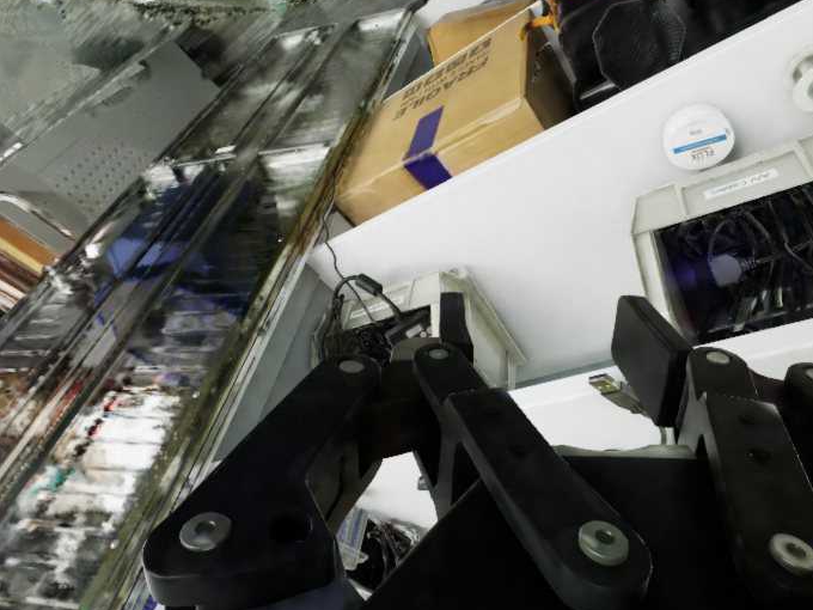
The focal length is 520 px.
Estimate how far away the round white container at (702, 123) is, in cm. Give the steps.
Real size ≈ 6.3 cm
Edges: (682, 108), (711, 166)
Size in the image = √((711 - 682)² + (166 - 108)²) = 65 px
Distance from the camera = focal length · real size / size in the image = 520 · 6.3 / 65 = 50.4 cm
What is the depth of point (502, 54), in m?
0.776
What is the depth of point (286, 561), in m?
0.066
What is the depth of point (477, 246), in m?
0.664
